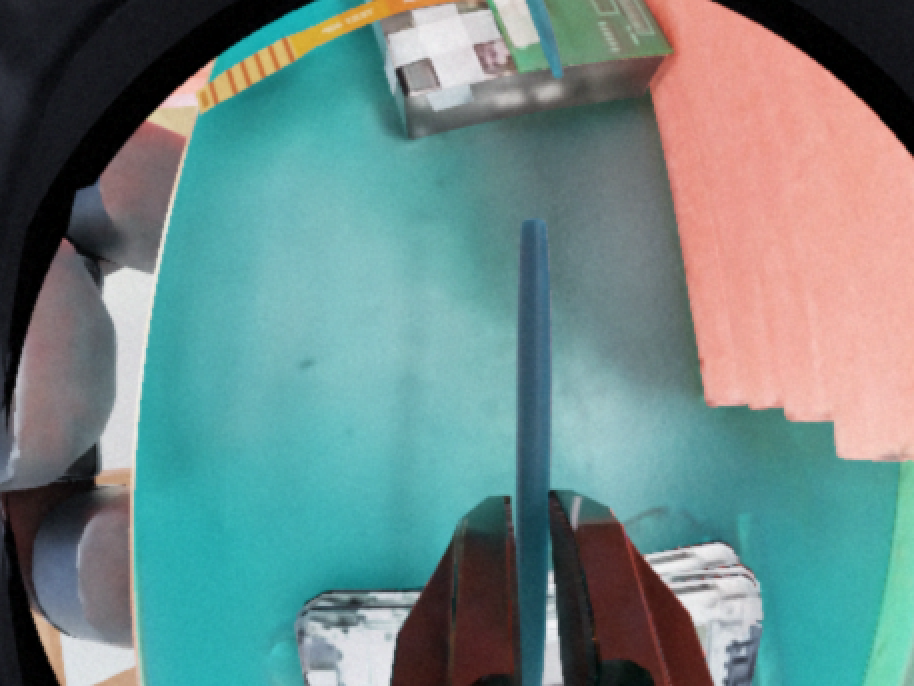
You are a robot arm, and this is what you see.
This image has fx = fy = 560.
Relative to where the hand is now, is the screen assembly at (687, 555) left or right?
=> right
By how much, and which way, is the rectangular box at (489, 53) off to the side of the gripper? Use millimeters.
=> left: 10 millimeters
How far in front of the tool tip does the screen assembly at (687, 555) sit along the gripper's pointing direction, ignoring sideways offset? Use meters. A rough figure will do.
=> about 0.05 meters
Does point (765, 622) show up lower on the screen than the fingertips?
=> yes
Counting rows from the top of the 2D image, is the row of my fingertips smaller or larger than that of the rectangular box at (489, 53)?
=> larger
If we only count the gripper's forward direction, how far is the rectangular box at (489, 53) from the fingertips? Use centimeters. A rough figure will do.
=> about 10 centimeters
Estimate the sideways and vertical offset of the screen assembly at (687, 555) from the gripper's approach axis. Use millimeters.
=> right: 60 millimeters, down: 58 millimeters
